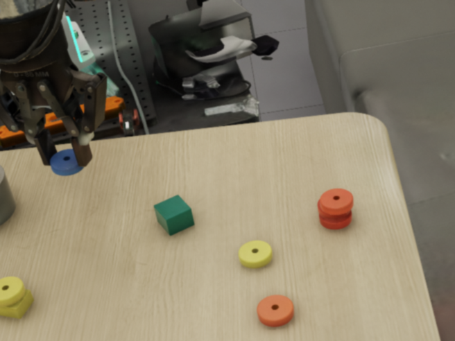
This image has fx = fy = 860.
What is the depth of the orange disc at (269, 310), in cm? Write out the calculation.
True size ≈ 3.7 cm
Edges: (256, 310), (294, 310)
Size in the image = 294 - 256 = 38 px
Distance = focal length * true size / size in the image = 860 * 3.7 / 38 = 83.7 cm
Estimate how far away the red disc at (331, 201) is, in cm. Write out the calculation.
True size ≈ 3.7 cm
Edges: (319, 201), (353, 201)
Size in the image = 353 - 319 = 34 px
Distance = focal length * true size / size in the image = 860 * 3.7 / 34 = 93.6 cm
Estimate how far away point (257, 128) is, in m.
1.130
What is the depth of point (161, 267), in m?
0.939
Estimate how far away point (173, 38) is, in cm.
136.3
